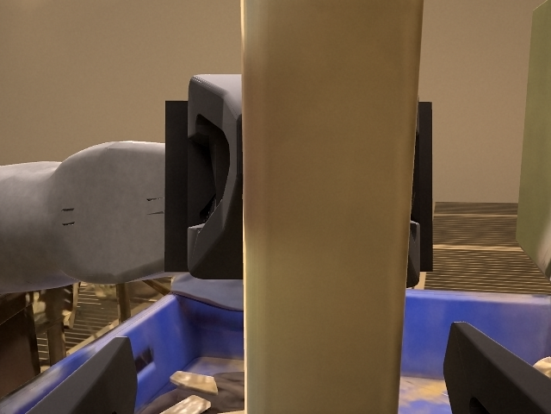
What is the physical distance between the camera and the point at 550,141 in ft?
2.231

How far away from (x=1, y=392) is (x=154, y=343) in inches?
20.52

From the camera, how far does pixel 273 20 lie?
9.3 cm

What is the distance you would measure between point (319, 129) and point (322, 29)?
0.017m

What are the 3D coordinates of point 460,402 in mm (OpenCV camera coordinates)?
(36, 38, 106)

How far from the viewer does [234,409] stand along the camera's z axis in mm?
670

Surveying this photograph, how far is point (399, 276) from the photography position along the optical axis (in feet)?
0.344

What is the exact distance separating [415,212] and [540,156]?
634 mm

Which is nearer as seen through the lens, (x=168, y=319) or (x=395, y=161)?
(x=395, y=161)

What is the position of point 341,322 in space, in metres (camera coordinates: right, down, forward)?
(0.013, 0.023, 0.106)

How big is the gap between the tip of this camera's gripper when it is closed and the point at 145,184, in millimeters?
229

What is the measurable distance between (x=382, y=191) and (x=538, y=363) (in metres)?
0.661

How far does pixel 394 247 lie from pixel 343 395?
0.033 meters

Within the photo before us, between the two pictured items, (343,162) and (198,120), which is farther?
(198,120)

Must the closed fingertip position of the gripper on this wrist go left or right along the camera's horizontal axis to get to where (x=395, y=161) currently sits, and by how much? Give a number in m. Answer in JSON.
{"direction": "right", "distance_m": 0.019}

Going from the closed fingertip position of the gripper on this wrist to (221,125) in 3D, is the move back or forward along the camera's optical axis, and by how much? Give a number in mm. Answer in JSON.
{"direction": "forward", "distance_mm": 27}

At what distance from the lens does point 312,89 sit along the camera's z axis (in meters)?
0.096

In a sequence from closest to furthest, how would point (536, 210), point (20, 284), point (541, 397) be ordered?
1. point (541, 397)
2. point (20, 284)
3. point (536, 210)

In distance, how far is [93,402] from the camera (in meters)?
0.090

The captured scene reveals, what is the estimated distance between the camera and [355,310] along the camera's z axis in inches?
4.17

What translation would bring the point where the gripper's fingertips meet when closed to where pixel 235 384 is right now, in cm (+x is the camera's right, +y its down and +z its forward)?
(-5.6, 20.3, 59.8)

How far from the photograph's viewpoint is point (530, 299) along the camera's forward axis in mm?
690

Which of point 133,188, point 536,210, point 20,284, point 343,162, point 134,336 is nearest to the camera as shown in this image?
point 343,162

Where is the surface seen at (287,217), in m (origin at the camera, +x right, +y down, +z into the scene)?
(0.002, 0.002, 0.101)

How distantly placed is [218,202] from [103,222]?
19.3 centimetres

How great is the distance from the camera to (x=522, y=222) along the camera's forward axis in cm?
82.1

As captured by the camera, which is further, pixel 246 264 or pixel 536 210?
pixel 536 210
